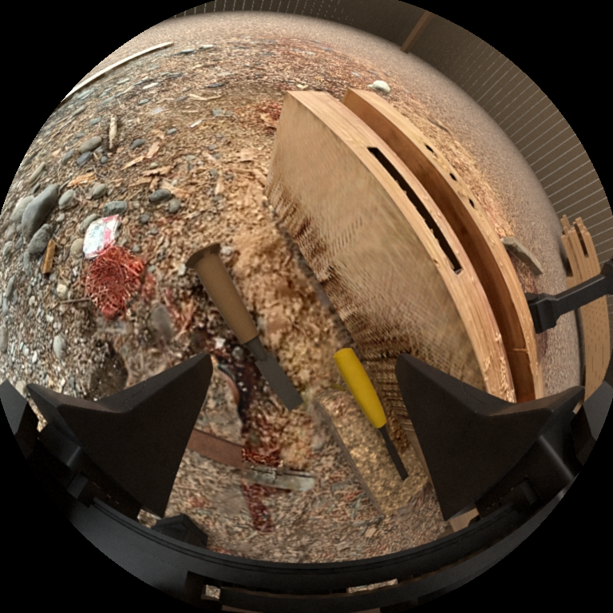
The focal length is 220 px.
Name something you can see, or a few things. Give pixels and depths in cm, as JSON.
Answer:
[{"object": "wide chisel", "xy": [207, 271], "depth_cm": 23.5}, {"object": "reddish-brown wood scrap", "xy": [256, 458], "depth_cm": 23.1}, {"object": "narrow chisel", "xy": [351, 376], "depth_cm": 22.4}]

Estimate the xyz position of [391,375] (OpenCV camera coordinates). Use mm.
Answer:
(92, 75, 219)

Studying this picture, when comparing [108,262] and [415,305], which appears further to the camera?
[108,262]

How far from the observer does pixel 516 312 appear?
5.57 inches

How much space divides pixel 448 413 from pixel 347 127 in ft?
0.605

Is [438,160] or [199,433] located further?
[199,433]

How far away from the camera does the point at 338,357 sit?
0.747 feet

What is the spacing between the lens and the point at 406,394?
0.081 m

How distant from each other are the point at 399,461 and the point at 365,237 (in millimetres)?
290

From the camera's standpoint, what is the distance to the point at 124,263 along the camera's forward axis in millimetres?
230

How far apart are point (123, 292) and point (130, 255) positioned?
54 mm

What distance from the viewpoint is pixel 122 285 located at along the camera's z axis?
223 millimetres

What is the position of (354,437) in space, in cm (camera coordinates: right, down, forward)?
(5.9, 16.1, 23.3)

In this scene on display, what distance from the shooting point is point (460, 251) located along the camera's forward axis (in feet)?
0.415

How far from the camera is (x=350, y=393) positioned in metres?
0.243

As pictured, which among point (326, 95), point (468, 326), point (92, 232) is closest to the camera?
point (468, 326)

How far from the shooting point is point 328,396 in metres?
0.255

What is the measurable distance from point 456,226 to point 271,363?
25.0 centimetres
